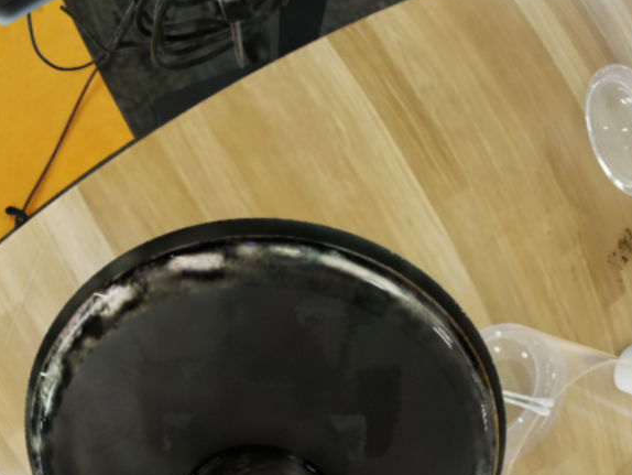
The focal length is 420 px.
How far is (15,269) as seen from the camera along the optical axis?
0.655 ft

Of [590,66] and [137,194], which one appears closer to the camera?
[137,194]

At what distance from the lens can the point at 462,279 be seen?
0.225m

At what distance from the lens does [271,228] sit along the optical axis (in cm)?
8.6

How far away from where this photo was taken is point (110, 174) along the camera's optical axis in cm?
20.6

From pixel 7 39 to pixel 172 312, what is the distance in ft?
4.263

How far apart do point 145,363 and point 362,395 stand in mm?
43

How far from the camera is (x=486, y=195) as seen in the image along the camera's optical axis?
226mm

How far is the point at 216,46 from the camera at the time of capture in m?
0.932

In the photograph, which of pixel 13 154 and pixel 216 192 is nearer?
pixel 216 192

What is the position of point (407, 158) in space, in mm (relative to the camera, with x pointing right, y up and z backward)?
(50, 43, -221)

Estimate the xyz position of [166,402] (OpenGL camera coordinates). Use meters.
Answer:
(-0.029, -0.033, -0.074)

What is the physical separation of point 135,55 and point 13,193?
0.479 metres

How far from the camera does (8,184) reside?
2.881 ft

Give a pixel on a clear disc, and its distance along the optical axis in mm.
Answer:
(627, 115), 220 mm

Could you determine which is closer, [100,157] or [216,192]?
[216,192]

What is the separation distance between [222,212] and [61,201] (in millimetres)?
94

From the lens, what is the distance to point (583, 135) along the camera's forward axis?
0.234m
